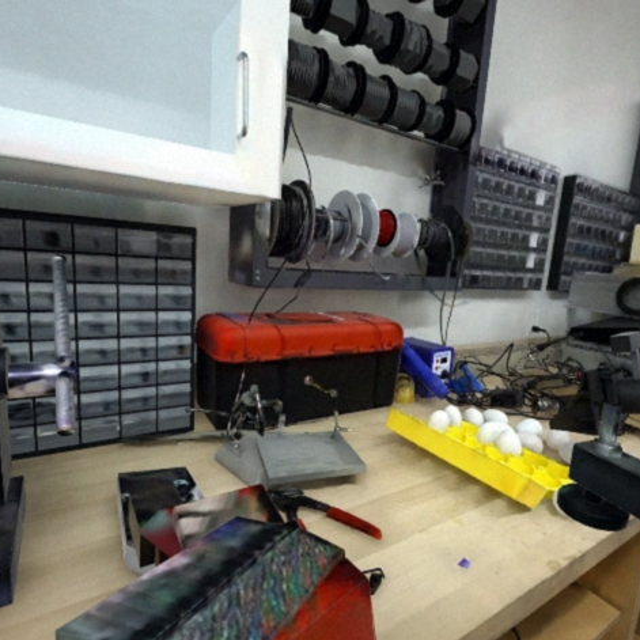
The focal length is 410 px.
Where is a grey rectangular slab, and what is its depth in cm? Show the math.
Position in the image: (306, 464)
Opposite edges: (261, 461), (354, 450)
Size in pixels = sqrt((354 - 261)^2 + (461 - 450)^2) = 94 px
Real size ≈ 15.9 cm
Distance = focal length * real size / size in pixels = 410 * 15.9 / 94 = 69.4 cm
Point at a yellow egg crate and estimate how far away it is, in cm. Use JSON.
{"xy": [544, 477], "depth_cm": 69.7}
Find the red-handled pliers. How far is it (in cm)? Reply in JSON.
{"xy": [277, 496], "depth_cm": 60.0}
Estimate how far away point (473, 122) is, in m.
1.136
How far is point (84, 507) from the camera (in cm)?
56.4
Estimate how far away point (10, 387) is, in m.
0.366
